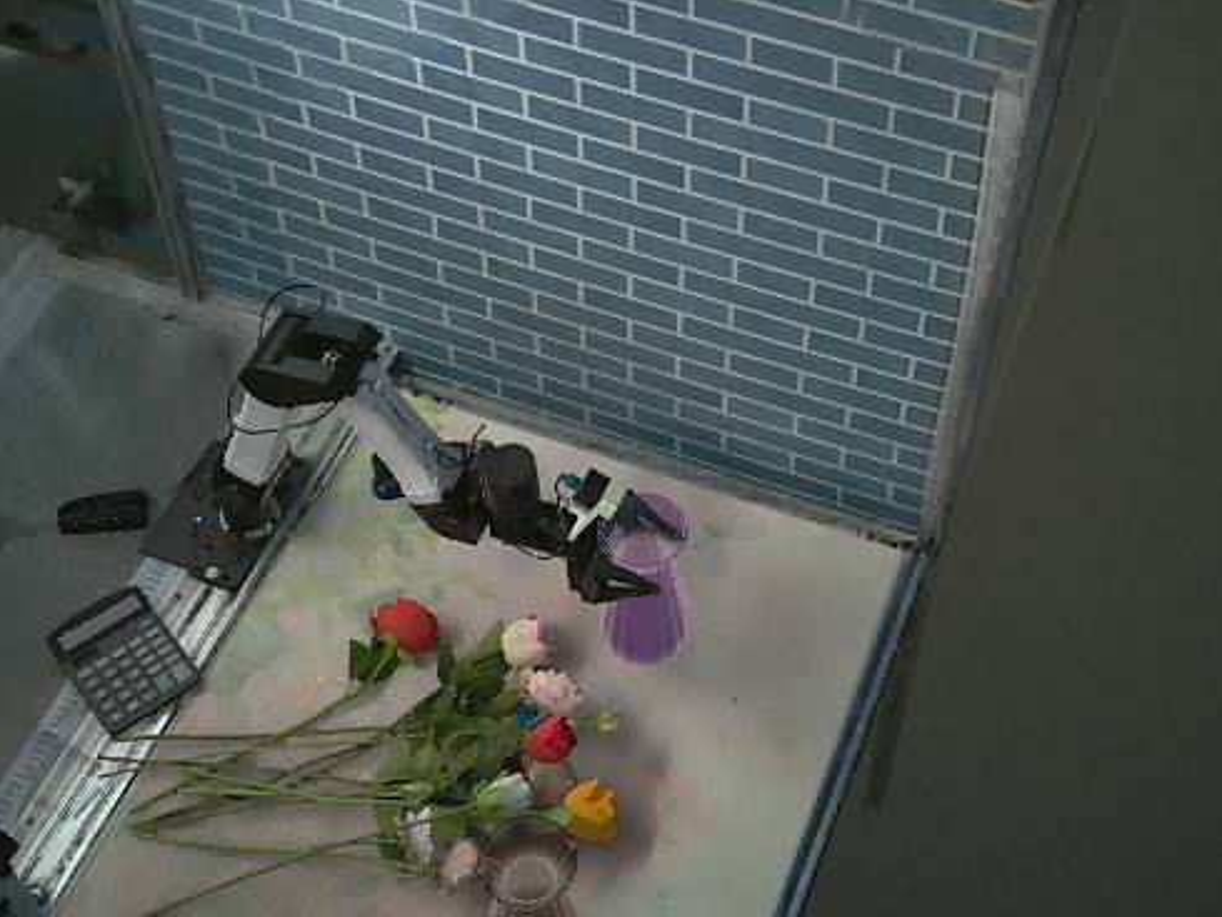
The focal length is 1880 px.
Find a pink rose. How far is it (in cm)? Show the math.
Pixel: (508, 643)
Edge pixels: (437, 664), (552, 635)
Size in pixels = √((552 − 437)² + (664 − 635)²) = 119 px
True size ≈ 13.6 cm
Depth = focal length × true size / size in pixels = 1880 × 13.6 / 119 = 214.9 cm
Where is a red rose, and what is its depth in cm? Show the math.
Pixel: (533, 745)
Edge pixels: (482, 751), (571, 731)
Size in pixels = √((571 − 482)² + (751 − 731)²) = 91 px
True size ≈ 10.0 cm
Depth = focal length × true size / size in pixels = 1880 × 10.0 / 91 = 206.6 cm
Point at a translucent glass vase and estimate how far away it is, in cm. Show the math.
Pixel: (523, 845)
Edge pixels: (477, 865), (576, 865)
Size in pixels = 576 − 477 = 99 px
True size ≈ 9.6 cm
Depth = focal length × true size / size in pixels = 1880 × 9.6 / 99 = 182.3 cm
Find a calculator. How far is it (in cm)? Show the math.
Pixel: (128, 673)
Edge pixels: (86, 607), (158, 709)
Size in pixels = √((158 − 86)² + (709 − 607)²) = 125 px
True size ≈ 15.0 cm
Depth = focal length × true size / size in pixels = 1880 × 15.0 / 125 = 225.6 cm
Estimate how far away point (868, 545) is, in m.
2.337
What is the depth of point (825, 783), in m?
2.155
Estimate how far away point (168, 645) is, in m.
2.174
